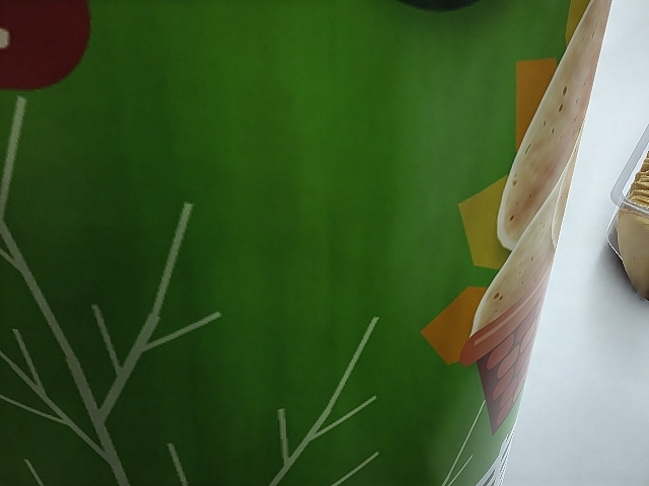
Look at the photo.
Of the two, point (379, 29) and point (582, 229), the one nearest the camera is point (379, 29).
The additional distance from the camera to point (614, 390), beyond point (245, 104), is 19.4 cm.
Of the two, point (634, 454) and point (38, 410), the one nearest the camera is point (38, 410).
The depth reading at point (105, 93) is 2.9 cm.
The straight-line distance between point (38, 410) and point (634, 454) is 21.6 cm.
